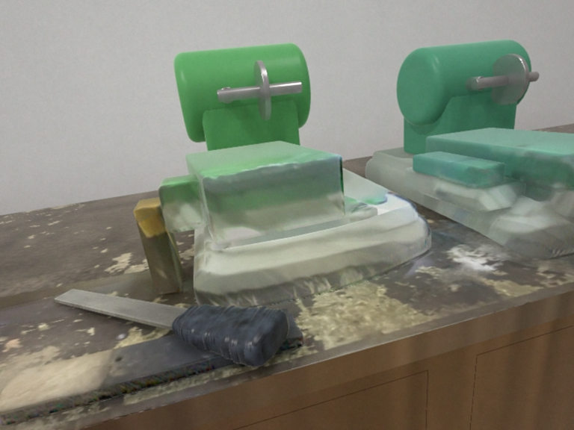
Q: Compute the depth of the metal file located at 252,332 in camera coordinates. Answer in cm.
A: 20.1 cm
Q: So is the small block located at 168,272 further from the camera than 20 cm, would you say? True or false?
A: True
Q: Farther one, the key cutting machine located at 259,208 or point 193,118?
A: Point 193,118
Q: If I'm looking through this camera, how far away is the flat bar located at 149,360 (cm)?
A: 22.2 cm
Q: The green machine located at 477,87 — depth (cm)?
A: 43.2 cm
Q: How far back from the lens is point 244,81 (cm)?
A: 38.8 cm
